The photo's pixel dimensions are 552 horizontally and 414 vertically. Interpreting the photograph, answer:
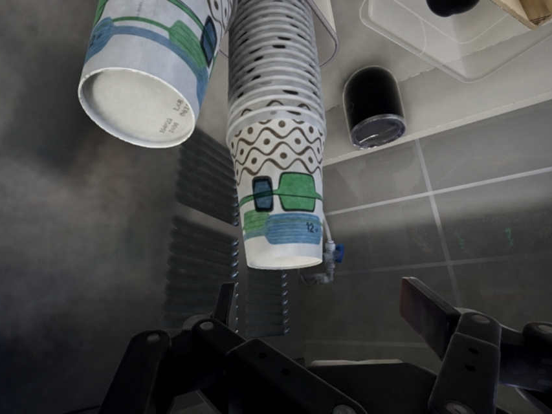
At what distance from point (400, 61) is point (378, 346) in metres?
0.439

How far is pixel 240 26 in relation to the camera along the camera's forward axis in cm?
26.5

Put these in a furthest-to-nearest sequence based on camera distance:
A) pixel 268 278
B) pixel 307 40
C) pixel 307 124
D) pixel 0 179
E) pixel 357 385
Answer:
pixel 268 278
pixel 307 40
pixel 307 124
pixel 0 179
pixel 357 385

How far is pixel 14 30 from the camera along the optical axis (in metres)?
0.162

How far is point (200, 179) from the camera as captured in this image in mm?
285

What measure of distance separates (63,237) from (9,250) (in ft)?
0.087

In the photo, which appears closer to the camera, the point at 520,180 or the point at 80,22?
the point at 80,22

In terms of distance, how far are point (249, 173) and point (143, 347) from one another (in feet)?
0.476

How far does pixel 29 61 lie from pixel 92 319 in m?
0.163

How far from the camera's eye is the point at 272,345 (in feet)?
1.097

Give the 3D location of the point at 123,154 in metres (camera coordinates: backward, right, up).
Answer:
(-0.211, -0.117, 0.040)

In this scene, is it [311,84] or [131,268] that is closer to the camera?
[131,268]

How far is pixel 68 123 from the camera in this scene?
17.9 centimetres

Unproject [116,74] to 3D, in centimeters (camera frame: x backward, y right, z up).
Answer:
(-13.3, -7.7, 6.4)

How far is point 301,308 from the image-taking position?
1.619ft

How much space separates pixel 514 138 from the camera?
0.426 m

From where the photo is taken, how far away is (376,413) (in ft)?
0.245

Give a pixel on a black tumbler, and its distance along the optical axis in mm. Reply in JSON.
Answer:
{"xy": [380, 88], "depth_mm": 445}
